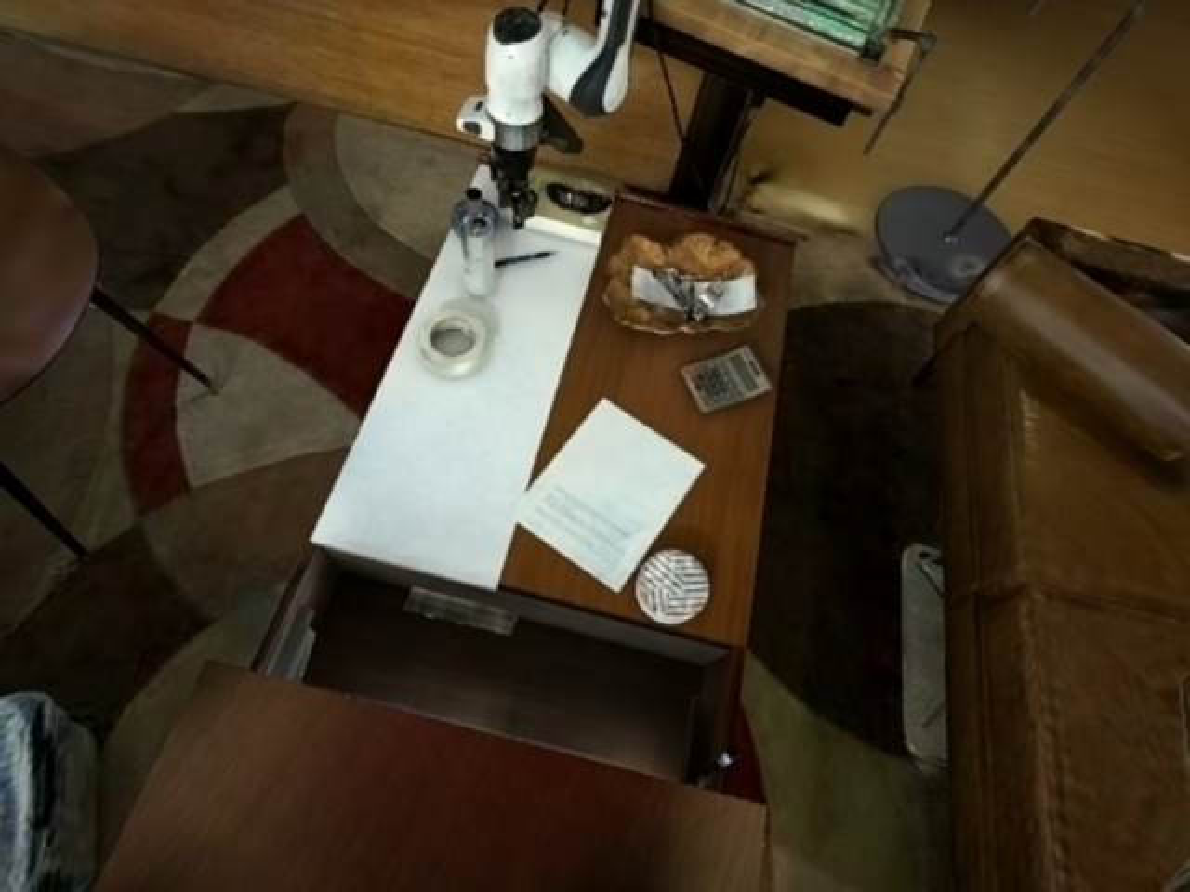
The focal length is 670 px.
Width-wise, the rectangular white paper at column 625, row 498 comes in at 0.22 m.
Lengthwise, the calculator at column 737, row 378 comes in at around 0.14 m.
The distance between the camera and the rectangular white paper at column 625, row 498 comes out to 1.11 m.
